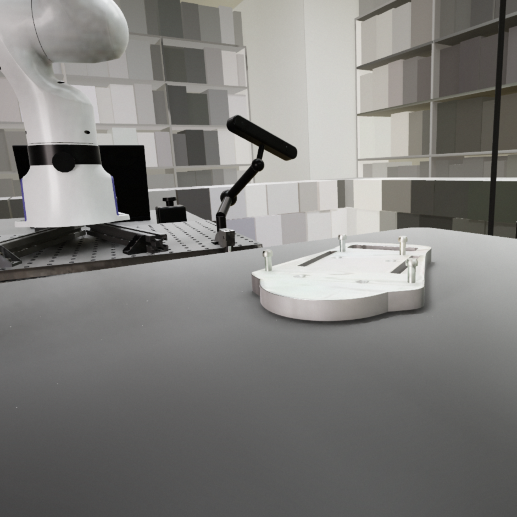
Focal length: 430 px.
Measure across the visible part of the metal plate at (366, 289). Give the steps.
Real size ≈ 17.9 cm
Opposite edges: (251, 277), (425, 277)
Apparent size = 425 - 251 = 174 px
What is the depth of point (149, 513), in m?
0.172
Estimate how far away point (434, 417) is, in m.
0.229
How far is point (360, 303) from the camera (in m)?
0.375
